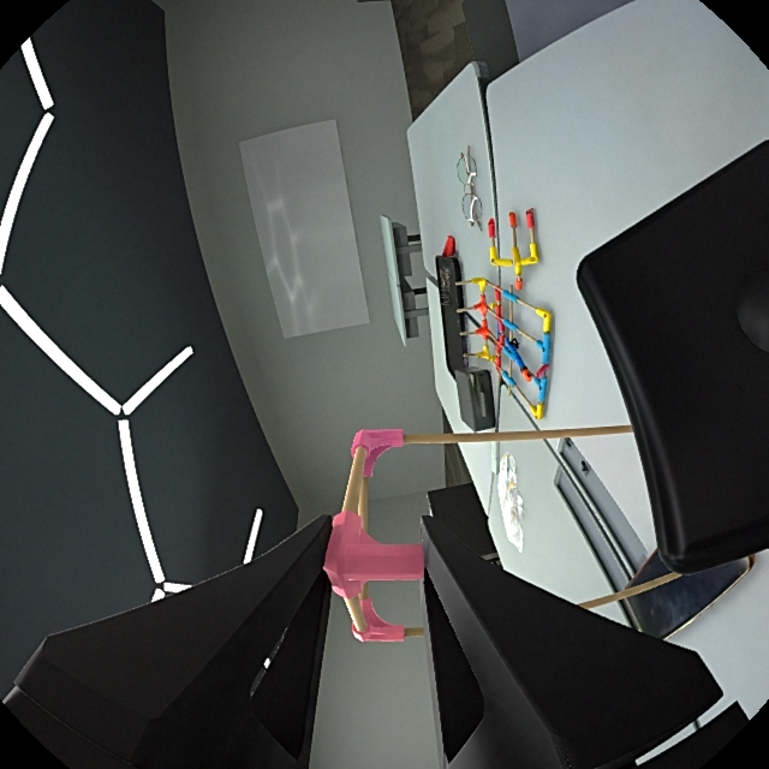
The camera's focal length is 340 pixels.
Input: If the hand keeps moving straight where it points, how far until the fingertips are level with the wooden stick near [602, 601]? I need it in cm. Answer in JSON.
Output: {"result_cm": 3}
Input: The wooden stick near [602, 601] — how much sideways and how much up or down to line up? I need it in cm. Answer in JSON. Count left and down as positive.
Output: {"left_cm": -12, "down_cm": 9}
